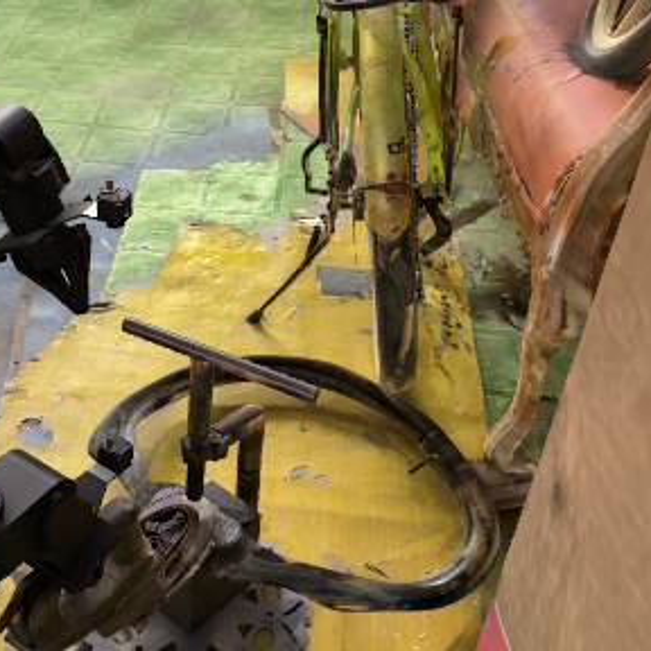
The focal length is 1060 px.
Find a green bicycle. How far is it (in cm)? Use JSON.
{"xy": [392, 139], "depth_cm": 122.9}
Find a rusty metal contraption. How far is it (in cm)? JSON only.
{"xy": [204, 444], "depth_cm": 110.4}
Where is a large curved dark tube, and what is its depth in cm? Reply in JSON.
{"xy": [469, 563], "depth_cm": 123.4}
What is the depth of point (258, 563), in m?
1.151
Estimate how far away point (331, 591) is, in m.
1.109
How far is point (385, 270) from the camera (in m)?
1.281
